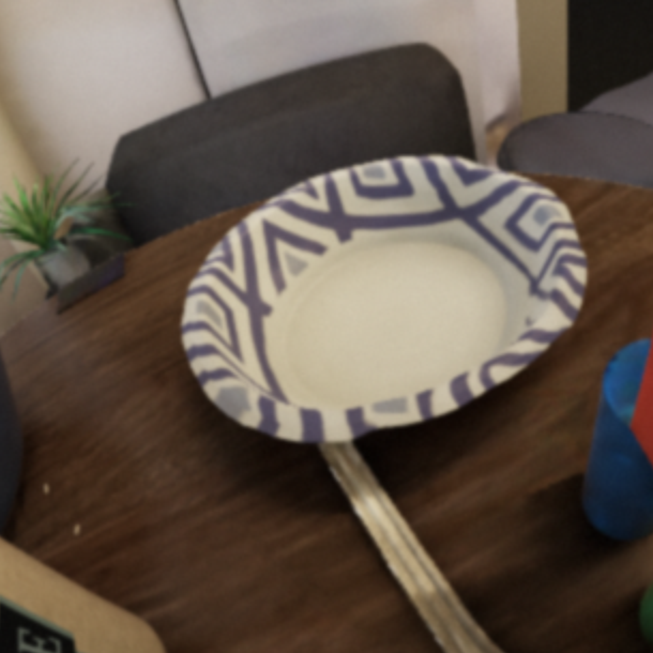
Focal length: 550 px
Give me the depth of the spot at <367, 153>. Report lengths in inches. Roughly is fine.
52
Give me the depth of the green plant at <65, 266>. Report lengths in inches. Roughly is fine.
39
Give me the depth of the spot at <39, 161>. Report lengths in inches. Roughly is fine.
60
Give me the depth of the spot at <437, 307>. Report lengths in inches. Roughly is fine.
9
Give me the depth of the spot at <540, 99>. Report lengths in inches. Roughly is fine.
64
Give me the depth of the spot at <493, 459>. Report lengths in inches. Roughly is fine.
7
